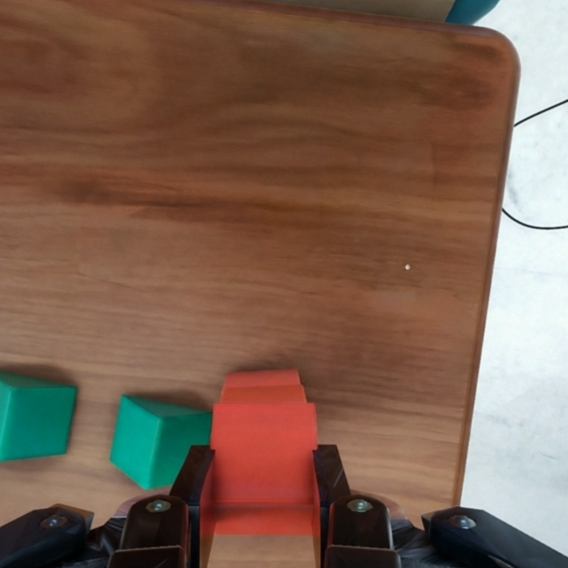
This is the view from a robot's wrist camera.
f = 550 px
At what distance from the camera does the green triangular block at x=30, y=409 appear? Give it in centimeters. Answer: Maybe 21.4 centimetres.
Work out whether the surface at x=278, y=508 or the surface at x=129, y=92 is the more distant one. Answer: I'd go with the surface at x=129, y=92.
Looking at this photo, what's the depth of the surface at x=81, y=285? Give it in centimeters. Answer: The depth is 22.6 centimetres.
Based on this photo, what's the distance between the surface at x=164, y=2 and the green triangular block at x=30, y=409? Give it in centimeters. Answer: approx 16.8 centimetres
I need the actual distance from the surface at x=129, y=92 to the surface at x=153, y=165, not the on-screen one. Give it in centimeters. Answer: My estimate is 3.0 centimetres.
